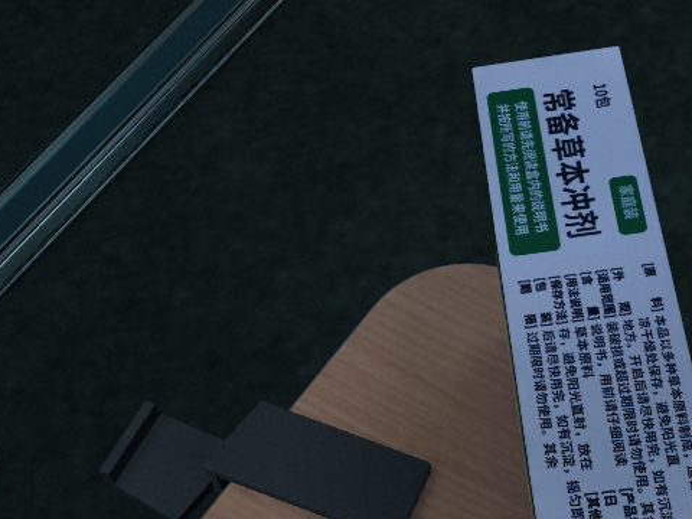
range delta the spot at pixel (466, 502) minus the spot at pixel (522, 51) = -90 centimeters
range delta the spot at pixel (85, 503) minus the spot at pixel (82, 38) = -28 centimeters
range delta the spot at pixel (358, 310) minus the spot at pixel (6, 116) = -18 centimeters
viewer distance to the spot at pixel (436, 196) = 112 centimeters
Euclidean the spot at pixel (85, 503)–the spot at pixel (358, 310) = 25 centimeters
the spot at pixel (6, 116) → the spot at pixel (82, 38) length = 11 centimeters
